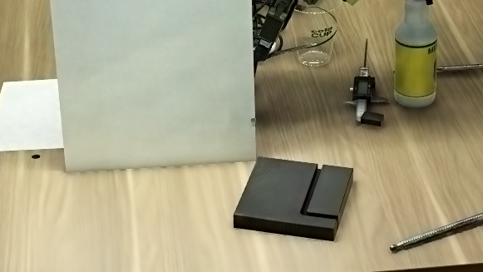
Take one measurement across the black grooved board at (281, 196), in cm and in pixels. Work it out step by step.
True span ≈ 15.0 cm
Endpoints: (243, 191), (345, 205)
Span in pixels = √((345 − 243)² + (205 − 191)²) = 103 px
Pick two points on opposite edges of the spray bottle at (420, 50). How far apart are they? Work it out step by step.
True span ≈ 6.8 cm
Endpoints: (394, 50), (437, 51)
Span in pixels = √((437 − 394)² + (51 − 50)²) = 43 px
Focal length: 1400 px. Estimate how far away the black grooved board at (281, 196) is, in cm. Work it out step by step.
Distance = focal length × true span / span in pixels = 1400 × 15.0 / 103 = 203.9 cm
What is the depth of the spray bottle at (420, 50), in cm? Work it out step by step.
Distance = focal length × true span / span in pixels = 1400 × 6.8 / 43 = 221.4 cm
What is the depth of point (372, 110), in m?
2.300
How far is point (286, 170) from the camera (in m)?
2.101
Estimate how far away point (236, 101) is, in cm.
213.2
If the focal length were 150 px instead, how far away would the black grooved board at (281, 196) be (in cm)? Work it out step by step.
Distance = focal length × true span / span in pixels = 150 × 15.0 / 103 = 21.8 cm
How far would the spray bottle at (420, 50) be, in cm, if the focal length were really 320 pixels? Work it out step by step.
Distance = focal length × true span / span in pixels = 320 × 6.8 / 43 = 50.6 cm
